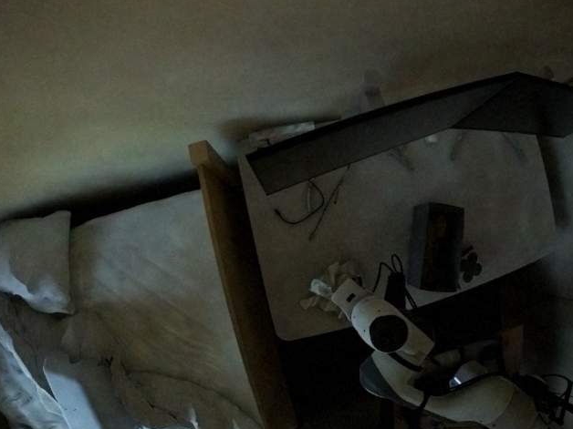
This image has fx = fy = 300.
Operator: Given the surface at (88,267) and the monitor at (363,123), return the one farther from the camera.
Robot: surface at (88,267)
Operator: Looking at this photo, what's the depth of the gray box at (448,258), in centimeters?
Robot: 95.5
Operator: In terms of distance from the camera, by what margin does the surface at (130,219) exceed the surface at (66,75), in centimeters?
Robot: 77.7
